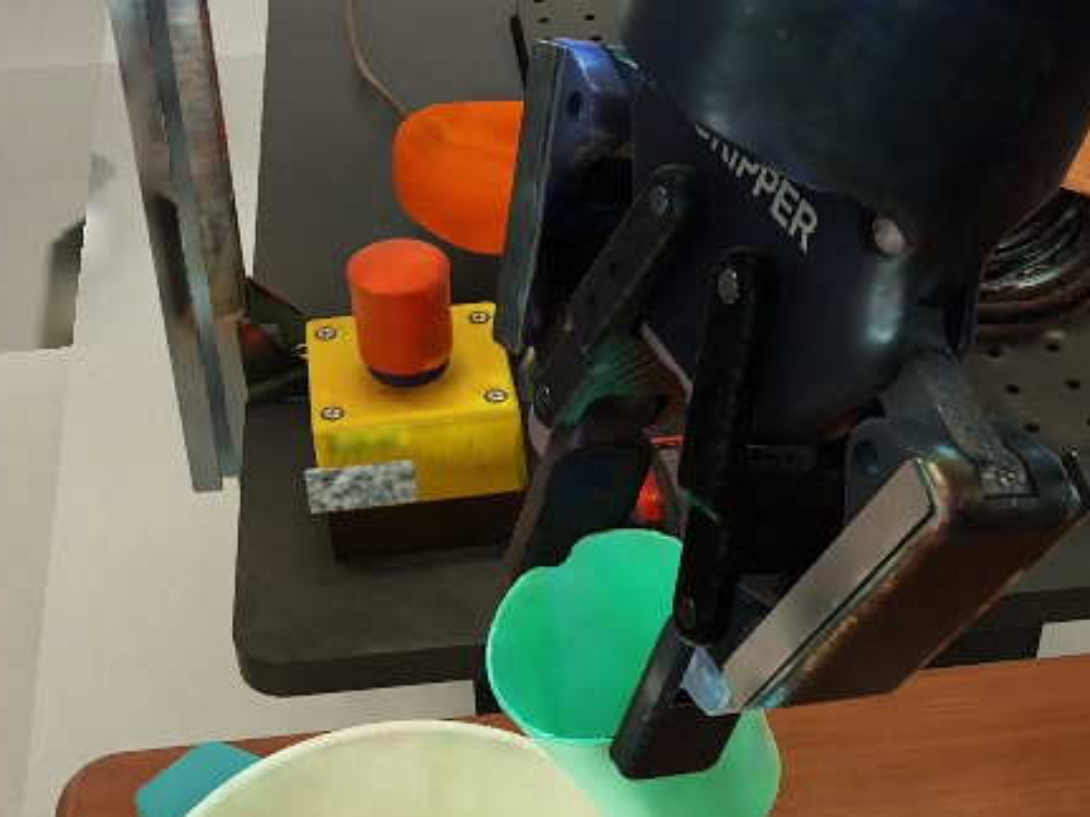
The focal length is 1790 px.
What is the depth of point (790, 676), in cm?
28.1
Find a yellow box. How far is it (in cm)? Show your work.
Position in the image: (416, 385)
Endpoints: (390, 240), (424, 550)
Size in pixels = sqrt((424 - 390)^2 + (550 - 240)^2) = 312 px
Real size: about 11.3 cm
Depth = focal length * real size / size in pixels = 1790 * 11.3 / 312 = 64.8 cm
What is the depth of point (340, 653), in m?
0.619
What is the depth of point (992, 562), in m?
0.267
